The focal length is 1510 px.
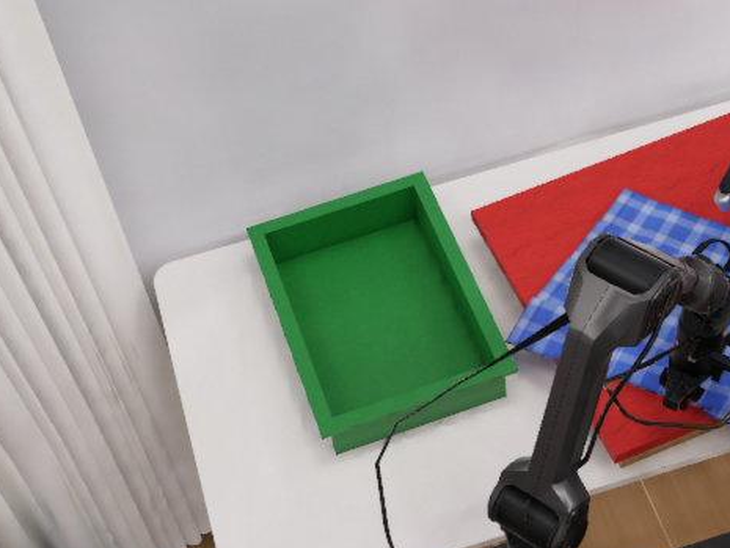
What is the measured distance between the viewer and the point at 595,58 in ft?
7.318

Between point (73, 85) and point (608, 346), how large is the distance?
86.1 centimetres

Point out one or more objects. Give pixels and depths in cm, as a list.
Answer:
- tub [357, 333]: 216.3 cm

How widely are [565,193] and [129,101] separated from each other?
0.635 metres

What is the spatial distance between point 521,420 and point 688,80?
635 millimetres

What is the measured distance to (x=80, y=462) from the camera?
247.6cm

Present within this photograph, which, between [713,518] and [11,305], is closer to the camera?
[11,305]

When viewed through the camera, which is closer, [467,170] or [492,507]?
[492,507]

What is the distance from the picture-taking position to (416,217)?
89.71 inches

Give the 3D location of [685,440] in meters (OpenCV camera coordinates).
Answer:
(0.422, 0.219, 1.996)

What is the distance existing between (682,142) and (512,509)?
810 mm

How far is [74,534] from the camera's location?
2.598 metres

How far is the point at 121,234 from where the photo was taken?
87.28 inches

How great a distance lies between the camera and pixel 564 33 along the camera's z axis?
217.3 centimetres

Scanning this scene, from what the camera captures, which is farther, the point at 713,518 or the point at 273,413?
the point at 713,518

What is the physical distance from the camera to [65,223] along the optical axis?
6.815 ft

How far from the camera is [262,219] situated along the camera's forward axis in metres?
2.301

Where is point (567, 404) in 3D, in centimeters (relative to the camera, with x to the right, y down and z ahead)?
(20.5, 13.2, 153.5)
